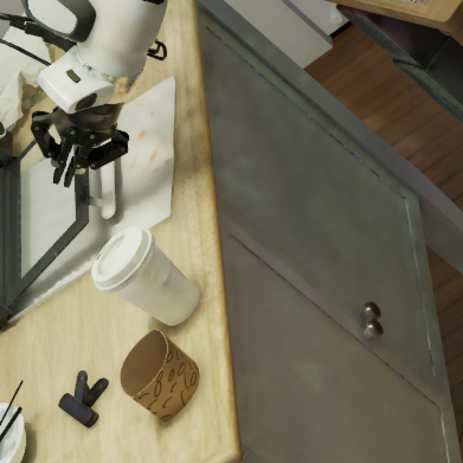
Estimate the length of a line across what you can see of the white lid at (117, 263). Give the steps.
Physical span ≈ 9.3 cm
Endpoints: (96, 285), (150, 231)
Apparent span = √((150 − 96)² + (285 − 231)²) = 76 px
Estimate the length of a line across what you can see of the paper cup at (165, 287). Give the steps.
Physical span ≈ 6.4 cm
Endpoints: (145, 311), (179, 271)
Apparent span = √((179 − 145)² + (311 − 271)²) = 52 px
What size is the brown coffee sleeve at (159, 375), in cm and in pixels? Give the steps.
Physical span ≈ 8.6 cm
Endpoints: (136, 402), (182, 350)
Apparent span = √((182 − 136)² + (402 − 350)²) = 69 px
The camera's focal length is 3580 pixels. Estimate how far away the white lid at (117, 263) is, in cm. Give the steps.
Depth = focal length × physical span ÷ apparent span = 3580 × 9.3 ÷ 76 = 438.1 cm
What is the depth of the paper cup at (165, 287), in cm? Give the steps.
Depth = focal length × physical span ÷ apparent span = 3580 × 6.4 ÷ 52 = 440.6 cm
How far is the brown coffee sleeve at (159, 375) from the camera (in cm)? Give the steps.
Depth = focal length × physical span ÷ apparent span = 3580 × 8.6 ÷ 69 = 446.2 cm
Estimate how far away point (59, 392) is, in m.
4.485
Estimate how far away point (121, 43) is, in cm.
432.6
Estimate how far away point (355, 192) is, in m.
4.967
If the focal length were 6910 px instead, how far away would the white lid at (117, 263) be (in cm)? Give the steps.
Depth = focal length × physical span ÷ apparent span = 6910 × 9.3 ÷ 76 = 845.6 cm
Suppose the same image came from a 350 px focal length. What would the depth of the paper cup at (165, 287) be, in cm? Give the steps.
Depth = focal length × physical span ÷ apparent span = 350 × 6.4 ÷ 52 = 43.1 cm
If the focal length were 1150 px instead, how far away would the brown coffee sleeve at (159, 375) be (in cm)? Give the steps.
Depth = focal length × physical span ÷ apparent span = 1150 × 8.6 ÷ 69 = 143.3 cm
